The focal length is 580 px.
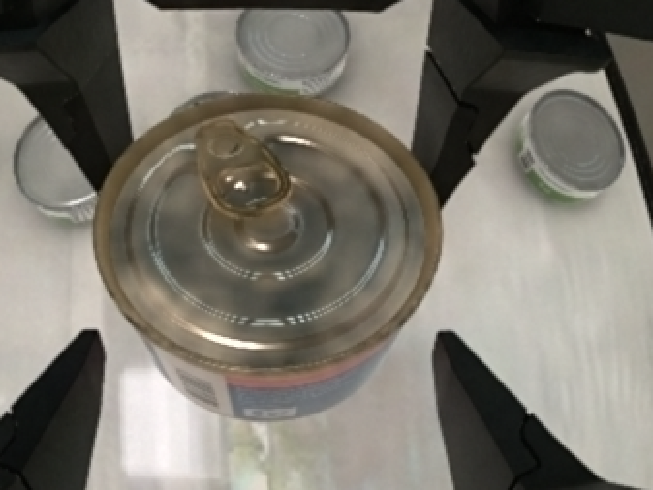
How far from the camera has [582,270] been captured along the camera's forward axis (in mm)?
411

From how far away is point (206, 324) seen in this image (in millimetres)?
122

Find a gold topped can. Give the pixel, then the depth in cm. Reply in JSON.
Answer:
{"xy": [268, 245], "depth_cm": 13.9}

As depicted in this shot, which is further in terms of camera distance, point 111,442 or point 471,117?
point 111,442

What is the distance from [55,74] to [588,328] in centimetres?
39.5

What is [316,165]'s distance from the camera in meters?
0.15

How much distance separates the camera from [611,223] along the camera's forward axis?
1.393ft

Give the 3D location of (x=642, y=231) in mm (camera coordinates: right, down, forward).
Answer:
(260, -10, 426)

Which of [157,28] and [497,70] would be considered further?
[157,28]

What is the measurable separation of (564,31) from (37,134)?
36.0cm

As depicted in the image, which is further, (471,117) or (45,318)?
(45,318)

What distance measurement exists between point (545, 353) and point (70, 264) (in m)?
0.34

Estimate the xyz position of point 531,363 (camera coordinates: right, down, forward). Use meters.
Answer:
(0.147, 0.084, 0.387)

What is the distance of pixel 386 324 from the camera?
0.13 m

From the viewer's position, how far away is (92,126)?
0.13 metres

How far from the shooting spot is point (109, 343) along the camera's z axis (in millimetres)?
363

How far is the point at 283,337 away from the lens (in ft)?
0.40

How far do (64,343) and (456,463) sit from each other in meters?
0.31
